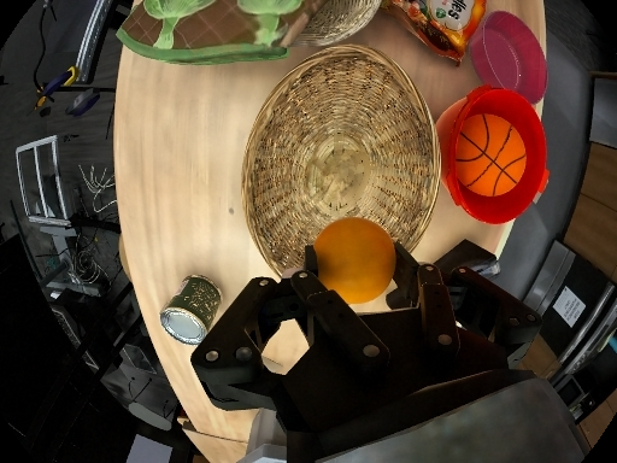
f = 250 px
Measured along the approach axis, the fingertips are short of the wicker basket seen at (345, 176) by 10.2 cm.
